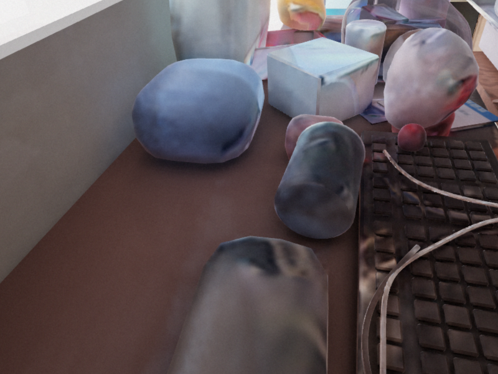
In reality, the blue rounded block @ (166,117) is 6.0 inches wide.
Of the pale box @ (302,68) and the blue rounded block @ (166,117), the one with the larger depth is the pale box.
